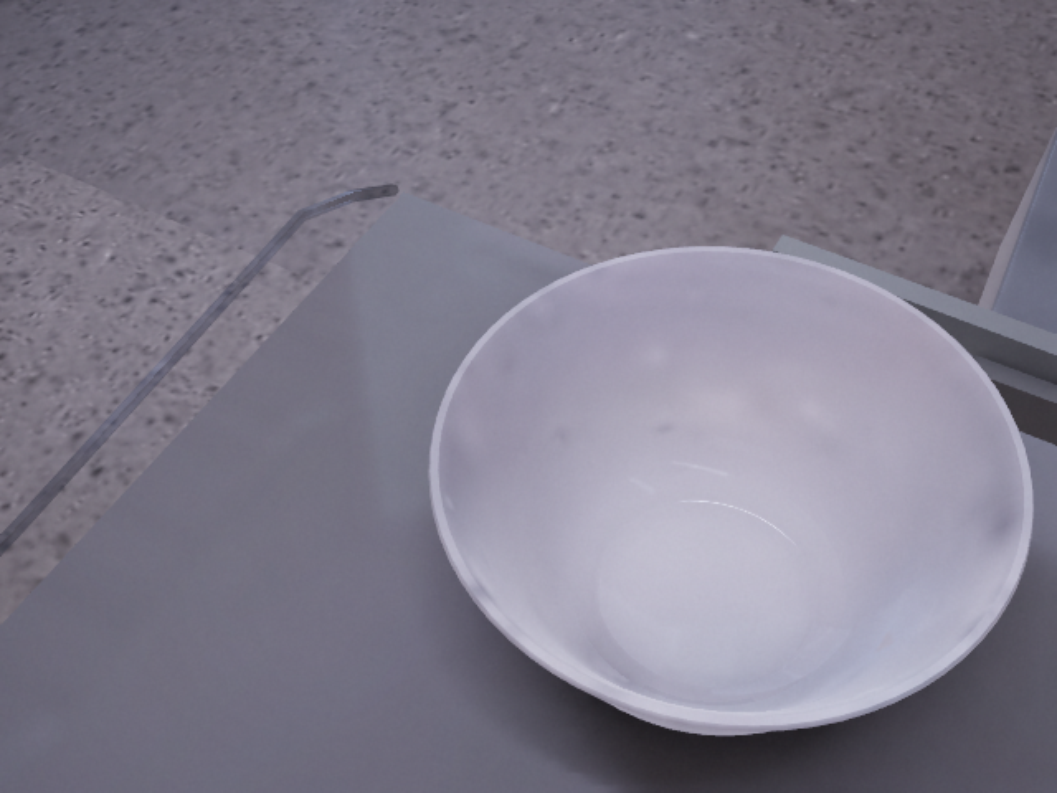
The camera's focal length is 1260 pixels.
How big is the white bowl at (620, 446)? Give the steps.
Physical span: about 12.4 cm
Opposite edges: (434, 521), (1026, 456)
Apparent span = sqrt((1026 - 434)^2 + (521 - 456)^2) = 596 px
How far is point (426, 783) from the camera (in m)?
0.290
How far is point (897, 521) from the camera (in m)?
0.293
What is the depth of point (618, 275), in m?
0.303
